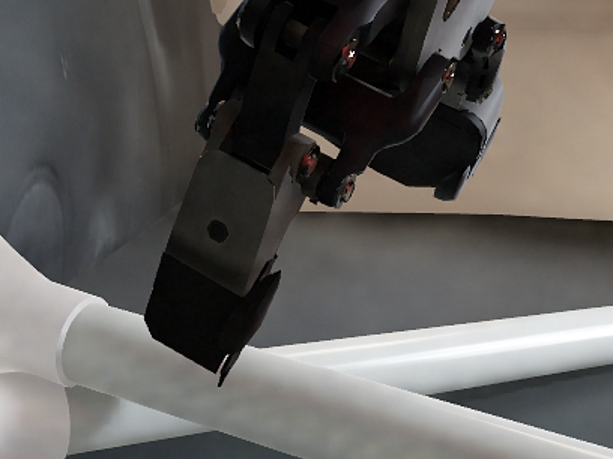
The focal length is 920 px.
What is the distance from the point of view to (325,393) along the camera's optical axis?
0.837 ft

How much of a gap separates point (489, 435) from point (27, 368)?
0.472ft

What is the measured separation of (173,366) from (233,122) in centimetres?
10.5

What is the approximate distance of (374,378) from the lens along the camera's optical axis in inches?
13.85

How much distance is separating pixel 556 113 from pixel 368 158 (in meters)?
0.668

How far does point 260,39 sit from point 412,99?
36 mm

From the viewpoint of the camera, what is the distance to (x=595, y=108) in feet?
2.679

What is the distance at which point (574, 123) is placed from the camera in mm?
823

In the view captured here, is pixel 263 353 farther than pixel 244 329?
Yes

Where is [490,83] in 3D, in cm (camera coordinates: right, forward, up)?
(5.2, 26.4, 4.1)

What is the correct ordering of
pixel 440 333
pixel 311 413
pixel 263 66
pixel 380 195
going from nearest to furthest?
pixel 263 66 < pixel 311 413 < pixel 440 333 < pixel 380 195

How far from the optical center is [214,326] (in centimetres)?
20.1

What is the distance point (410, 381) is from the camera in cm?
36.2

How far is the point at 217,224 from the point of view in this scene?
0.193 m

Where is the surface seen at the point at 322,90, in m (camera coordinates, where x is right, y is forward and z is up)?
(0.003, 0.196, 0.029)

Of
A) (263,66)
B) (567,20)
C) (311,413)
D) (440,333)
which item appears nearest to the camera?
(263,66)

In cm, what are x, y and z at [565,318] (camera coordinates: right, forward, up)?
(11.5, 41.6, -4.0)

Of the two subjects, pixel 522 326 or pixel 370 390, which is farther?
pixel 522 326

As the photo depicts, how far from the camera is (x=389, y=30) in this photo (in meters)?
0.211

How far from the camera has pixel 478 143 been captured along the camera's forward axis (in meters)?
0.283

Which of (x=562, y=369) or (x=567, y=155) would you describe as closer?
(x=562, y=369)

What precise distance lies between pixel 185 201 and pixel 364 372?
0.173 meters

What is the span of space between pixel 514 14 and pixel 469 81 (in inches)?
21.82
